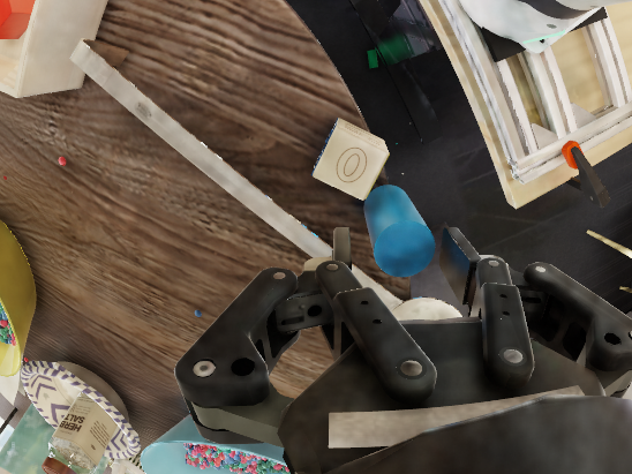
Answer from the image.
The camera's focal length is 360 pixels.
* **fingertip centering move for the long metal bar seen at (102, 74):** left by 5.9 inches, up by 3.6 inches
* **the patterned plate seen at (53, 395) left/right of gripper:** left
* **approach-axis distance from the gripper tips to the long metal bar seen at (102, 74):** 0.3 inches
* **the red block seen at (10, 10) position wrt fingertips:** left by 9.2 inches, up by 5.9 inches, forward by 0.5 inches
* **jaw tip to the spot at (258, 163) distance:** 3.7 inches
* **the spot at (195, 34) lateral side relative to the gripper:** left
* **fingertip plane to the patterned plate:** 1.2 inches
* **fingertips to the spot at (195, 34) along approach axis:** 2.0 inches
